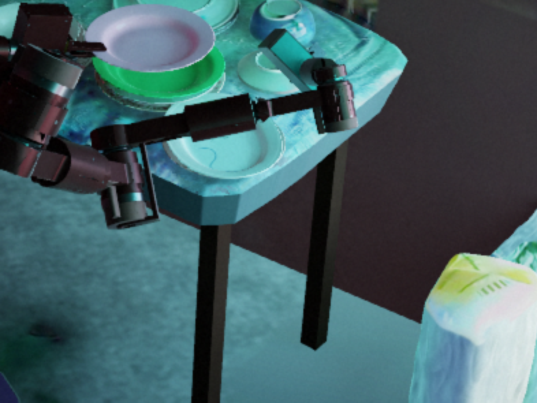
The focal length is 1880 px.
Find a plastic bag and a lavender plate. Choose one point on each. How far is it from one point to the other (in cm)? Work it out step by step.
Plastic bag: at (466, 332), depth ≈ 341.9 cm
Lavender plate: at (135, 33), depth ≈ 343.0 cm
Difference across the image ≈ 81.3 cm
Depth difference = 343.0 - 341.9 = 1.1 cm
Total distance = √(difference across the image² + depth difference²) = √(81.3² + 1.1²) = 81.3 cm
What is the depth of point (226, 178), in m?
3.174
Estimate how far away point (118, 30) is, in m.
3.424
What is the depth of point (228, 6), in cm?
366.4
